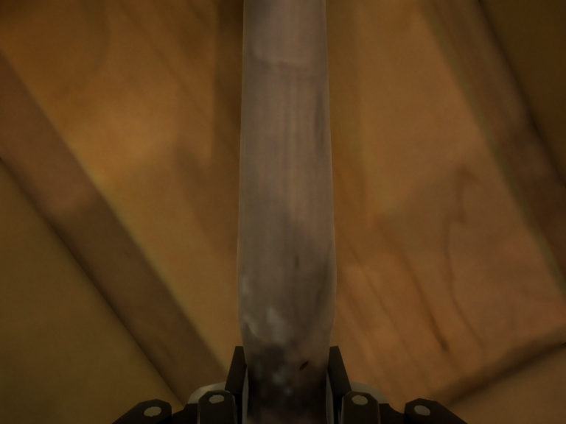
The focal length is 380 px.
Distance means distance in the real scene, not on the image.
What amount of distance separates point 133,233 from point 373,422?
0.146 m

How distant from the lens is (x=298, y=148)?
0.128m

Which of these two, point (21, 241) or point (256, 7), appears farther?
point (21, 241)

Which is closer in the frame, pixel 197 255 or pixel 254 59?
pixel 254 59

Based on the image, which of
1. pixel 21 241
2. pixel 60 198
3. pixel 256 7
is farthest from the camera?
pixel 60 198

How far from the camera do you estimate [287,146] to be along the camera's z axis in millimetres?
127

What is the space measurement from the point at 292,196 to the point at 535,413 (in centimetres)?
16.9

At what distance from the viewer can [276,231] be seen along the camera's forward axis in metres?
0.129

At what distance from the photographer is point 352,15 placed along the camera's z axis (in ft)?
0.588

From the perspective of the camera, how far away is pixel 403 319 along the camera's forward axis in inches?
8.16

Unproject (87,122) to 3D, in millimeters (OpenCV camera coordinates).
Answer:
(-98, -45, 188)

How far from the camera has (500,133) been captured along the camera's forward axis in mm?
190

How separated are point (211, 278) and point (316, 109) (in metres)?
0.113

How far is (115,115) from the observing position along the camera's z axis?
0.613 feet

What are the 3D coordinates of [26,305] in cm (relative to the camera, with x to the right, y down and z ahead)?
(-10.7, 3.9, 15.7)

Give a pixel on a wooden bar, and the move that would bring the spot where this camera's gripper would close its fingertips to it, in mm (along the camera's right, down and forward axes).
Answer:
(278, 383), offset (-3, -6, -30)

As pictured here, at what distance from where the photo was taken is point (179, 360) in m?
0.211

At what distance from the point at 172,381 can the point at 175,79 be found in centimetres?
16.4
